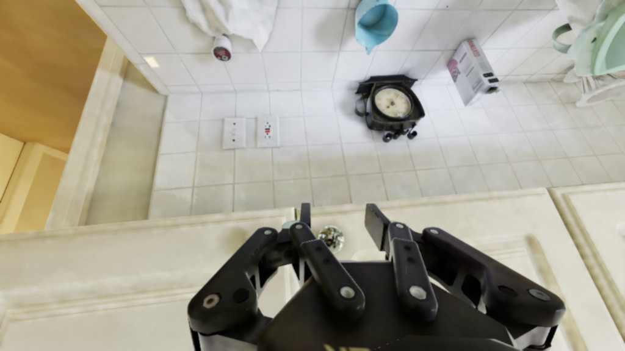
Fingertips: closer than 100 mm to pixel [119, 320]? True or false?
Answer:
False
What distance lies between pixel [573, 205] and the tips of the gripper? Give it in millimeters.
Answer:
378 mm
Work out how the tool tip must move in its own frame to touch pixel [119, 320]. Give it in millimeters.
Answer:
Left by 216 mm, down by 119 mm, forward by 6 mm
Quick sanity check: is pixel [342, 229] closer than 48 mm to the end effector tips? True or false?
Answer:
False
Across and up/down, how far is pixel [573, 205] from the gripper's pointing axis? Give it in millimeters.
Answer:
Right by 364 mm, down by 42 mm
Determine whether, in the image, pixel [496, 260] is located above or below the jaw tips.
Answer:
Below
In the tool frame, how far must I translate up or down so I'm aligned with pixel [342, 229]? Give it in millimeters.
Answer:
Down by 56 mm
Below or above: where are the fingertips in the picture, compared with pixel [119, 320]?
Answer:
Above
